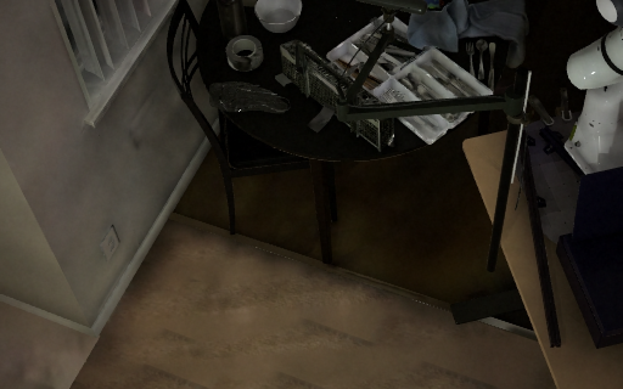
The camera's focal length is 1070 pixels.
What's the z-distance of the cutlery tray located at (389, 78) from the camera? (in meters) 3.49 m
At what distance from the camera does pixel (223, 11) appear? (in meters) 3.55 m
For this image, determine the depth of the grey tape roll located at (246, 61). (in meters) 3.56 m
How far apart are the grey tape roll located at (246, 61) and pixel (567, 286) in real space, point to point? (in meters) 1.34 m
